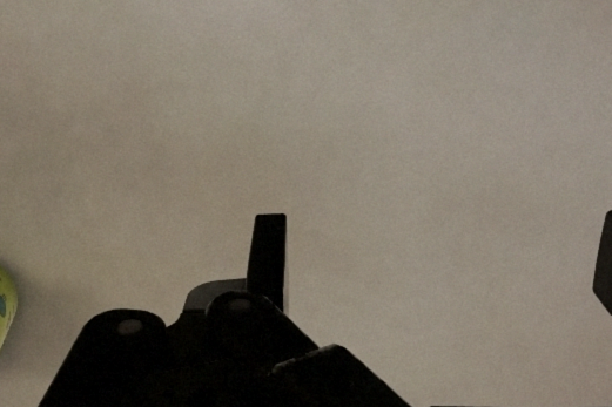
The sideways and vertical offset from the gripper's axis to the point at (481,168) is 12.8 centimetres to the right and 13.3 centimetres down.
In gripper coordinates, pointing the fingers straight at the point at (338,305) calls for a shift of 1.3 centimetres to the right and 25.4 centimetres down.
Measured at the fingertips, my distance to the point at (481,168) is 44.0 centimetres.
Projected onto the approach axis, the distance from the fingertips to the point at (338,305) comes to 36.5 centimetres.
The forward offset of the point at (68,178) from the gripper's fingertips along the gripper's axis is 33.5 centimetres.
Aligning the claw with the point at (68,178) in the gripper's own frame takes 21.1 centimetres to the left and 12.7 centimetres down.
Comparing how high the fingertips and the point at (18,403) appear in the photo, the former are higher.
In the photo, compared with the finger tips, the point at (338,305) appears lower.
